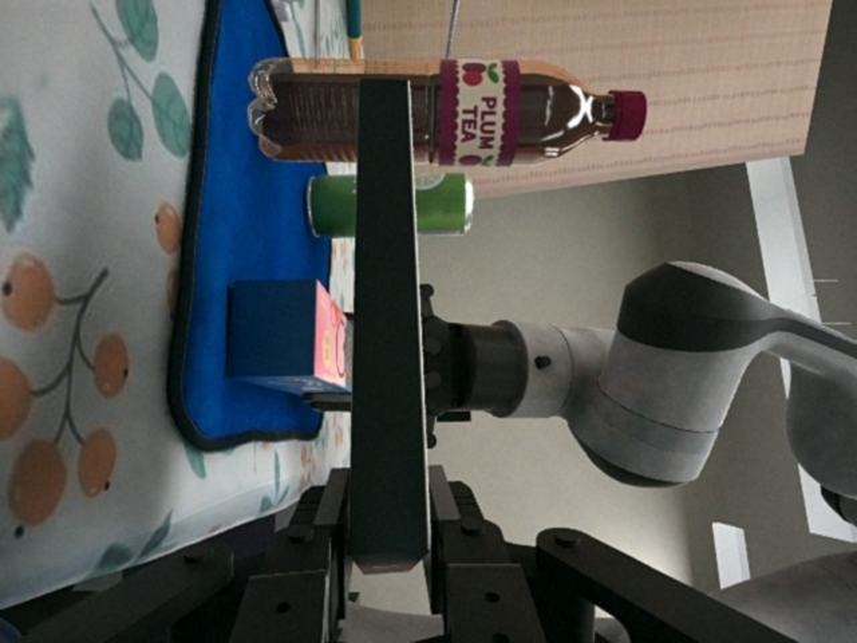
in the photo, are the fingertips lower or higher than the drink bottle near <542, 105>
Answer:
lower
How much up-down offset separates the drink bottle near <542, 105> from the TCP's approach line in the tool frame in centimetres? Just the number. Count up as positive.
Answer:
16.4
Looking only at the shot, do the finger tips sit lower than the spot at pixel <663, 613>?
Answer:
no
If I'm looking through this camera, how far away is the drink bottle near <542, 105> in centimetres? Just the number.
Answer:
30.0
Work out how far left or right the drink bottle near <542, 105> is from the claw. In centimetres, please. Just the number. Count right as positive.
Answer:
9.2
